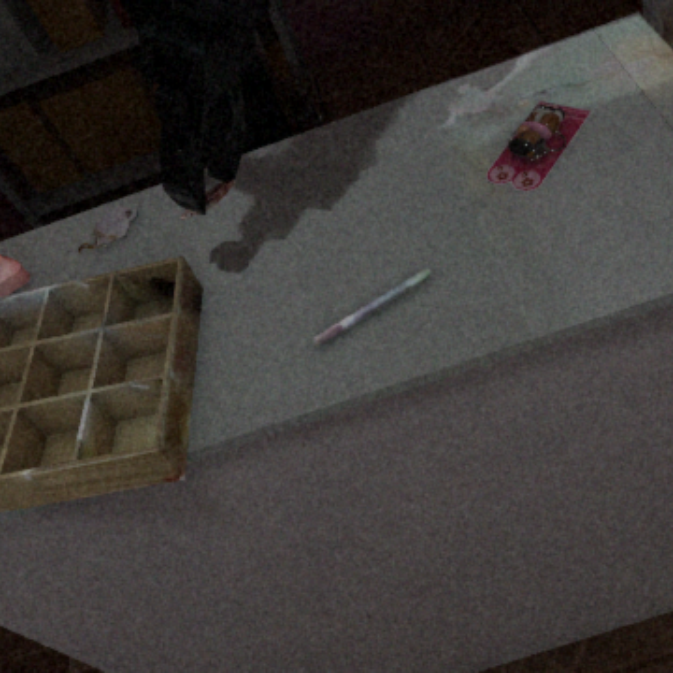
[request] How much jaw opening does the pink keychain card at (x=533, y=156) require? Answer in cm.
[reply] Roughly 5.3 centimetres
[request] Range to the wooden divided tray? Answer in cm.
[reply] Roughly 64.5 centimetres
